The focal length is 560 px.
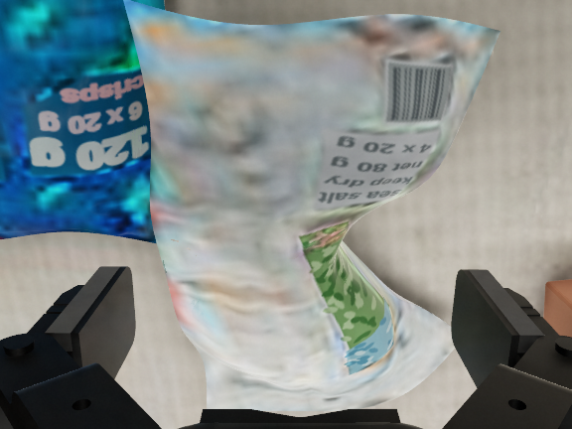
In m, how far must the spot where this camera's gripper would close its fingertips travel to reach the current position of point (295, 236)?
0.021

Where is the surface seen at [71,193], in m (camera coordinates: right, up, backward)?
(-0.077, 0.008, -0.202)

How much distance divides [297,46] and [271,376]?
0.121 metres

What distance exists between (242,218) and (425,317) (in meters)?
0.111

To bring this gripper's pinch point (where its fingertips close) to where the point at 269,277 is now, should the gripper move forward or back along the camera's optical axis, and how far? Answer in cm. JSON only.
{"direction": "forward", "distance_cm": 2.6}

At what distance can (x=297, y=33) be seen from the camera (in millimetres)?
149

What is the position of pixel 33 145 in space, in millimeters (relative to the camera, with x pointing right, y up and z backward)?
(-85, 23, -191)

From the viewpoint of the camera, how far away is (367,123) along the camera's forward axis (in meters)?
0.150

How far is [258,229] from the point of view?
16.8 cm

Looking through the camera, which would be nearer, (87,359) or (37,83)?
(87,359)

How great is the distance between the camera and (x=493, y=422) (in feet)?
0.245

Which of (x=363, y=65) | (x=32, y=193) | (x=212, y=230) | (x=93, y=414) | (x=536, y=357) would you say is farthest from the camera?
(x=32, y=193)

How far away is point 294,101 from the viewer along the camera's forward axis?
0.149m

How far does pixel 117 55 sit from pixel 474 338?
0.145 m

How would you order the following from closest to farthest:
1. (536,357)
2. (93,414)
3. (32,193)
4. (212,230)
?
(93,414), (536,357), (212,230), (32,193)

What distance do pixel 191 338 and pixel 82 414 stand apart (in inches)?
5.64

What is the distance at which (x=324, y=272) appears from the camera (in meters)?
0.186

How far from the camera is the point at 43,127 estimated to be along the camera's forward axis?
0.618 feet

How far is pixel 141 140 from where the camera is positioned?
209mm

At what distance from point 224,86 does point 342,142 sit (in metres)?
0.035

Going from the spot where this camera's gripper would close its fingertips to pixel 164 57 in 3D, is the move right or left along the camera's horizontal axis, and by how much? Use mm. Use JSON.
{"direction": "left", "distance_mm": 36}

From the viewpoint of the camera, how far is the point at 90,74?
0.187 m

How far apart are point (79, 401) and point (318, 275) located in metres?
0.112

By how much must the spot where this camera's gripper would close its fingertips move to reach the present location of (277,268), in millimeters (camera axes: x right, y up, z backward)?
(-5, 4, -25)

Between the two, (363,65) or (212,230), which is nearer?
(363,65)

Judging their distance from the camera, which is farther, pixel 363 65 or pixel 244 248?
pixel 244 248

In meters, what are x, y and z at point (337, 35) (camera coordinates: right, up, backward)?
(0.014, 0.048, -0.148)
